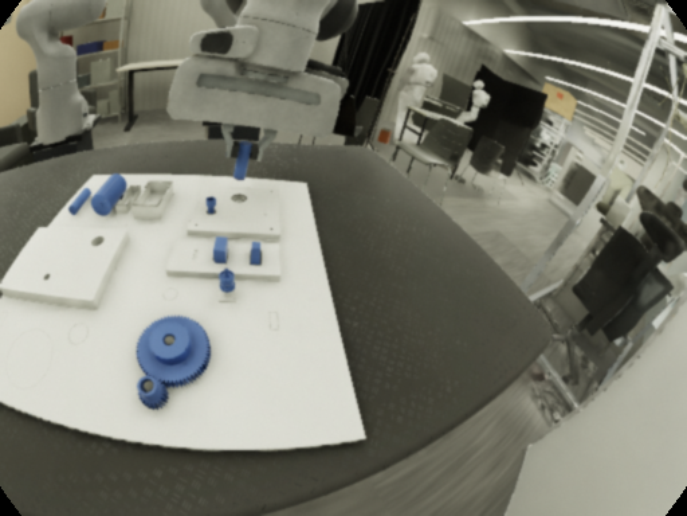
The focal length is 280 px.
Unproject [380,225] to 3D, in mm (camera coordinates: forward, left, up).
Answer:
(421, -55, 49)

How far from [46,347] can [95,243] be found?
13.4 cm

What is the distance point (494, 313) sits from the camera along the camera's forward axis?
12.99 inches

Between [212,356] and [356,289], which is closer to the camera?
[212,356]

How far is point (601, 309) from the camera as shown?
105.4 cm

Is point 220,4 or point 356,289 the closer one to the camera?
point 356,289

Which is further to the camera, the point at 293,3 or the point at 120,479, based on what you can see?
the point at 293,3

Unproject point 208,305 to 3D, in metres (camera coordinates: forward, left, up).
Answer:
(0.233, 0.121, -0.043)

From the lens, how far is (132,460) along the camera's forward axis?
121mm

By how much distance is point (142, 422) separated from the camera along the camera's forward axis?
14.0 cm

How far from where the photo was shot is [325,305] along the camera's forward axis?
26.9 centimetres

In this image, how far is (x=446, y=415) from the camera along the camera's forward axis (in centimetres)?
21.0

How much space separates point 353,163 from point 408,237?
0.856 ft

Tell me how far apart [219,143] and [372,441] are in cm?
59.0

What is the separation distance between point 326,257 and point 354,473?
0.765 feet

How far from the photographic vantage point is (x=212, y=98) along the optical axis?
247mm

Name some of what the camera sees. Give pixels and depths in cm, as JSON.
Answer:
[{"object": "blue peg", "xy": [244, 157], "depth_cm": 32.1}, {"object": "large blue cylinder", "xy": [103, 196], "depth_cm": 26.0}, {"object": "grey chair", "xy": [424, 159], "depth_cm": 201.8}, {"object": "office chair", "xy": [613, 301], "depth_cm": 96.8}]

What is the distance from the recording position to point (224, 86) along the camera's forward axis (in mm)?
245
